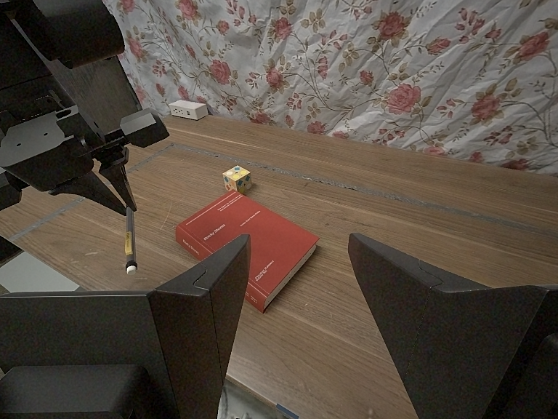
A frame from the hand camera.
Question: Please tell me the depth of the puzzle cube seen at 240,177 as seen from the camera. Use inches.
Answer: 21.7

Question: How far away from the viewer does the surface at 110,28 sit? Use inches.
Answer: 9.0

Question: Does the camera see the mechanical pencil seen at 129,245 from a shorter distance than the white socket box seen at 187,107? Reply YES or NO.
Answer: YES

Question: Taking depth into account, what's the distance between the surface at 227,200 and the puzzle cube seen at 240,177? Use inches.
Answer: 3.0

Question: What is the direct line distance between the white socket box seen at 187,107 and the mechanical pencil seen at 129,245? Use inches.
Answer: 33.0

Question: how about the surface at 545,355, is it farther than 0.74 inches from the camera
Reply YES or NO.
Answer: YES

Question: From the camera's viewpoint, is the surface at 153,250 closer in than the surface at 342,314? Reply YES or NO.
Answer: NO

